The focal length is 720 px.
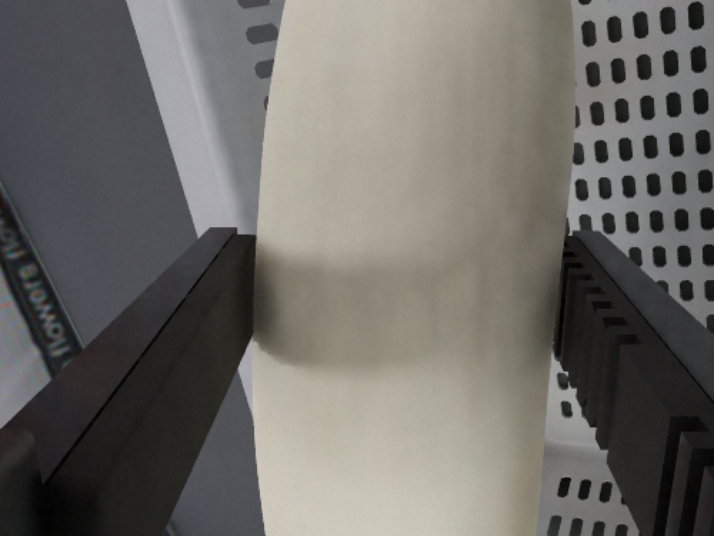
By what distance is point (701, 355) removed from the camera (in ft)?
0.193

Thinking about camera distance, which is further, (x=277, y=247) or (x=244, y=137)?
(x=244, y=137)

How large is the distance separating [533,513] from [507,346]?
0.108 feet

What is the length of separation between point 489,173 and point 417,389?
0.024 metres

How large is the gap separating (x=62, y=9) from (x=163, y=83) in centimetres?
18.3

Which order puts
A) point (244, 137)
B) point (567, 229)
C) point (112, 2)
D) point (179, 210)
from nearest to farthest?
point (244, 137)
point (567, 229)
point (112, 2)
point (179, 210)

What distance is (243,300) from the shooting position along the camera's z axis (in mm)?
86

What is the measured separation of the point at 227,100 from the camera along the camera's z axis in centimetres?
15.4

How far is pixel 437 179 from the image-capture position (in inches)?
2.69

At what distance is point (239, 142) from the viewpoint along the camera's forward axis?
0.157m

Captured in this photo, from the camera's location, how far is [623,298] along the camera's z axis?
7.2 cm

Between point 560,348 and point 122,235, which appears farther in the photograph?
point 122,235

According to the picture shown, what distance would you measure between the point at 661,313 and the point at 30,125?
33.1cm

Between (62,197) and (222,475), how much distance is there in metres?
0.158

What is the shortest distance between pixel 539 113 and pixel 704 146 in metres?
0.162

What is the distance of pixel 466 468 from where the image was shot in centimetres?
8.2

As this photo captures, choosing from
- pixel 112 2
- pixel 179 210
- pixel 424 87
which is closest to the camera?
pixel 424 87

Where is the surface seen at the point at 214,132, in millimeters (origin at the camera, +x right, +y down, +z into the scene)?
(-30, -28, 152)

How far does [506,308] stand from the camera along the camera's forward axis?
76mm

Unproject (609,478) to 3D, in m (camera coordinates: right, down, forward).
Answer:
(0.088, 0.073, 0.247)

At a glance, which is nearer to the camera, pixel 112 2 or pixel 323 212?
pixel 323 212

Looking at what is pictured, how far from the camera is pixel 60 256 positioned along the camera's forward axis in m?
0.365

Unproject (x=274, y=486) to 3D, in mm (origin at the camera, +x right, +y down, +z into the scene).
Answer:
(-11, 28, 94)
